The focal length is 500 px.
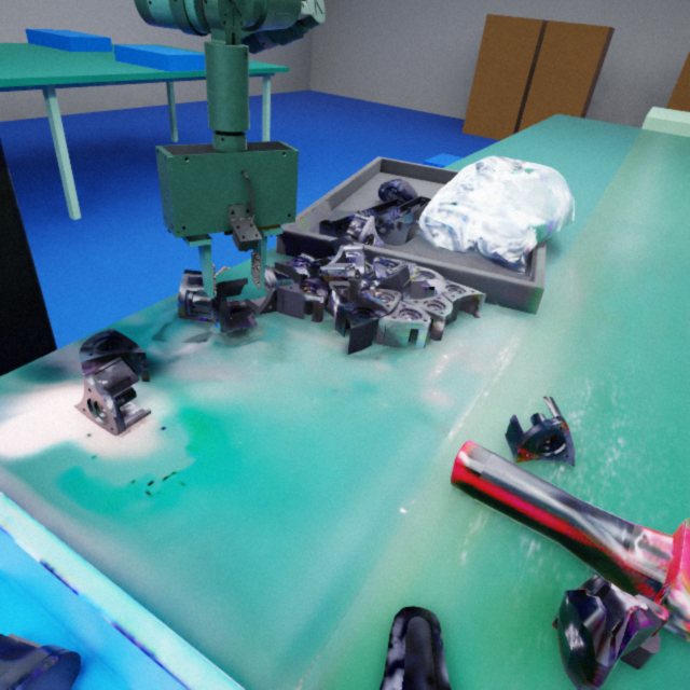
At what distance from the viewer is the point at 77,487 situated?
438mm

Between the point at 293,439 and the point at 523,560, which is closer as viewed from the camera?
the point at 523,560

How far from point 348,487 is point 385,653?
0.478 feet

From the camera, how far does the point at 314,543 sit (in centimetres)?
41.5

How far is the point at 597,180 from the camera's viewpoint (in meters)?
1.586

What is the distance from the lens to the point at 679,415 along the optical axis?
1.999 feet

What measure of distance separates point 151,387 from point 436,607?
0.369m

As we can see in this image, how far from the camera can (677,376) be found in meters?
0.681

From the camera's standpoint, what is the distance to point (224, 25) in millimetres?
475

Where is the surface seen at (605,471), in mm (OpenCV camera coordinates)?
(270, 131, 518)

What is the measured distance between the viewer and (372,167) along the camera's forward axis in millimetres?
1299

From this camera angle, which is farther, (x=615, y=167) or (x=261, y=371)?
(x=615, y=167)

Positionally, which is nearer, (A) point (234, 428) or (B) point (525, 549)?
(B) point (525, 549)

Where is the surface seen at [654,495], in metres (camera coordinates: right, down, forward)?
(0.308, 0.150, 0.497)

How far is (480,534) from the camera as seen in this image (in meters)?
0.439

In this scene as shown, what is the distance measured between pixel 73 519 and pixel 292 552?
18.3cm

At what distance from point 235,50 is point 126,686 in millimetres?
531
